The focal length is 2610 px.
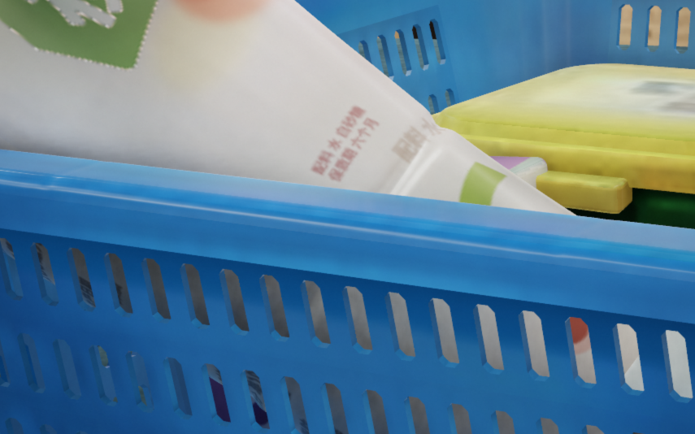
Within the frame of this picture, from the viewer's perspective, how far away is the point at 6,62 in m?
0.422

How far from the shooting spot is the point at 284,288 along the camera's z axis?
1.308 feet

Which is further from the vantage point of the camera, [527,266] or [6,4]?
[6,4]

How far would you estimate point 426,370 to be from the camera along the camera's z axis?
39.0 cm

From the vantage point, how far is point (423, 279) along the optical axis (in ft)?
1.183

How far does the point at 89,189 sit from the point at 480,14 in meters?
0.244

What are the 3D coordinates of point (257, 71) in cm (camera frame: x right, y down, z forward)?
(-1.5, -2.4, 42.9)

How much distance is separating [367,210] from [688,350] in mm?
49

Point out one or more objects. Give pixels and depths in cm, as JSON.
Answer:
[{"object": "blue basket", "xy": [45, 375], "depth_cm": 43.8}]

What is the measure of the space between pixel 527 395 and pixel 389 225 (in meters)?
0.036

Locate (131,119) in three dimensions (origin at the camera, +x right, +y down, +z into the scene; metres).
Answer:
(-0.035, -0.016, 0.422)

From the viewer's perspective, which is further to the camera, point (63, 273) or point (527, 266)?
point (63, 273)

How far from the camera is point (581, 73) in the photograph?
597 mm

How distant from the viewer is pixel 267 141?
0.425m

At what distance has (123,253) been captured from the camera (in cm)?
41.5

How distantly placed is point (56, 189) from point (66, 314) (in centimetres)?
3.7

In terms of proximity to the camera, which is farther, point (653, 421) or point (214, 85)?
point (214, 85)

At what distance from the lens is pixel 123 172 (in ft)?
1.311
